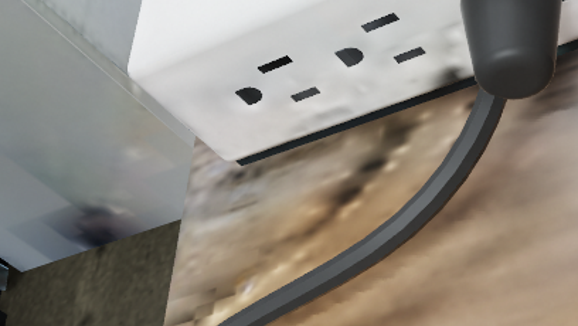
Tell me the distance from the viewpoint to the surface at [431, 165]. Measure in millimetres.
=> 310 mm.
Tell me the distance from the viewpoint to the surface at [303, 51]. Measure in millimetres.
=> 309 mm.
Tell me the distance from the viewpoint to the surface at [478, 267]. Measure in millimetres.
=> 286 mm.
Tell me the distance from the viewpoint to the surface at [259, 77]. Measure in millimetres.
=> 318 mm.
